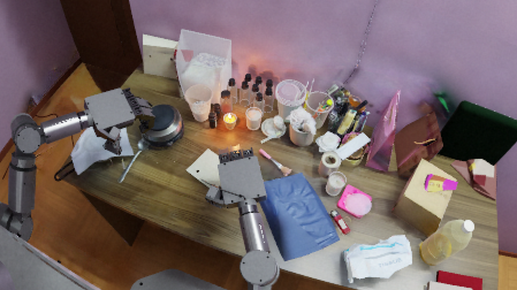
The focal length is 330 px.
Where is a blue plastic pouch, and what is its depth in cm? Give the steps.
Location: (291, 210)
Endpoints: (268, 225), (322, 203)
Size in pixels = sqrt((322 - 268)**2 + (225 - 203)**2) = 58 px
True size ~ 17.3 cm
Distance from the camera = focal length * true size / size in pixels = 330 * 17.3 / 58 = 98.4 cm
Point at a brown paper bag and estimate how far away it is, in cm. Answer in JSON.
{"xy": [426, 146], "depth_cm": 99.4}
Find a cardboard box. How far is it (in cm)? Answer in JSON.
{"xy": [413, 195], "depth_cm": 87.0}
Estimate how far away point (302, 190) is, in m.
0.977
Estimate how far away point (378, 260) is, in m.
0.785
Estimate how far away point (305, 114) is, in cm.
104.1
